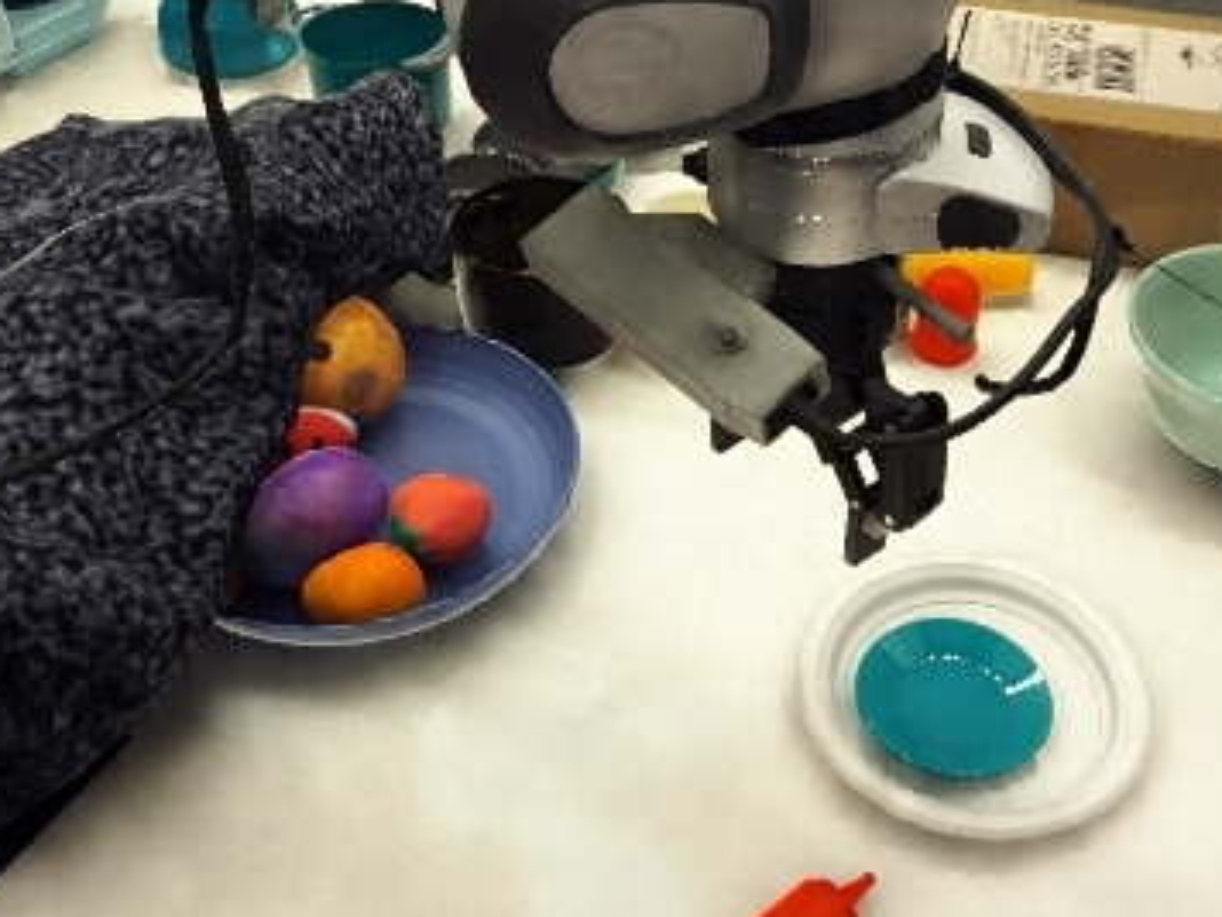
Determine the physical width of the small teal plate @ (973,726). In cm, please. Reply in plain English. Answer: Around 10.0 cm across.
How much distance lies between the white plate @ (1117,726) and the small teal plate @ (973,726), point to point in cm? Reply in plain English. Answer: roughly 7.0 cm
